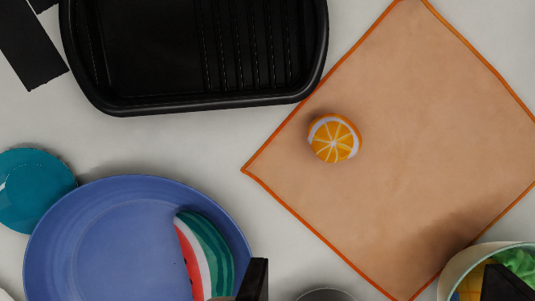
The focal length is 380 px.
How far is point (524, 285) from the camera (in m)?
0.133
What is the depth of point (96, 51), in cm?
38.2
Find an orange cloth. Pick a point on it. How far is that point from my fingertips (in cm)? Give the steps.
Where the fingertips would meet: at (370, 264), depth ≈ 16.8 cm
Orange cloth: at (433, 176), depth ≈ 45.4 cm
Ahead = object depth - fingertip depth = 45.4 - 16.8 = 28.6 cm
Right of the fingertips ≈ 13.6 cm
Down from the fingertips ≈ -4.7 cm
Total distance = √(ahead² + right² + down²) = √(28.6² + 13.6² + (-4.7)²) = 32.0 cm
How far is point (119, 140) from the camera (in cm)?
41.7
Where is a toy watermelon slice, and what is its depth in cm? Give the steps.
Pixel: (193, 227)
Opposite edges: (184, 263), (232, 251)
Size in pixels = √((232 - 184)² + (263 - 251)²) = 49 px
Actual size ≈ 5.3 cm
Depth = focal length × actual size / size in pixels = 380 × 5.3 / 49 = 41.1 cm
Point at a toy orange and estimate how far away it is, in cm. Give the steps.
Pixel: (336, 129)
Opposite edges: (322, 114), (345, 160)
Size in pixels = √((345 - 322)² + (160 - 114)²) = 51 px
Actual size ≈ 5.4 cm
Depth = focal length × actual size / size in pixels = 380 × 5.4 / 51 = 40.2 cm
